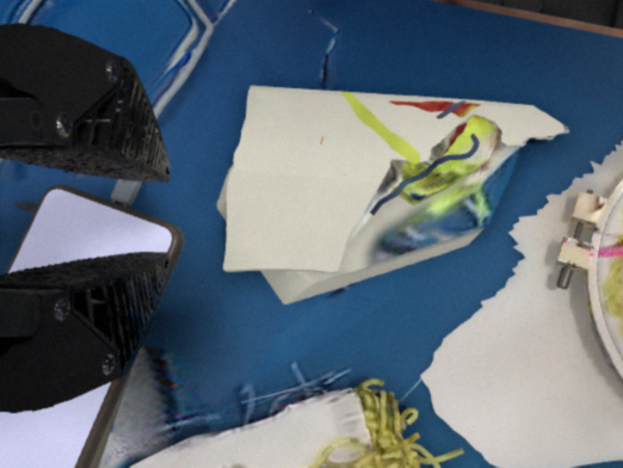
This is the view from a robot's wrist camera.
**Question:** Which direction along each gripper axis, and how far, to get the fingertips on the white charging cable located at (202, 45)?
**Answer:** Left 2.7cm / up 8.8cm / forward 10.9cm.

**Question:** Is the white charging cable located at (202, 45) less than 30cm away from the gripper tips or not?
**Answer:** Yes.

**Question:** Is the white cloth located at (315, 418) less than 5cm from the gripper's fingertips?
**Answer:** No.

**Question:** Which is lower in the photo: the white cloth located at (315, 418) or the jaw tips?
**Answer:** The white cloth located at (315, 418).

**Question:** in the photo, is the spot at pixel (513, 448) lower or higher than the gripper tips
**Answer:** Lower.

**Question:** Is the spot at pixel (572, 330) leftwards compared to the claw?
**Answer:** No.

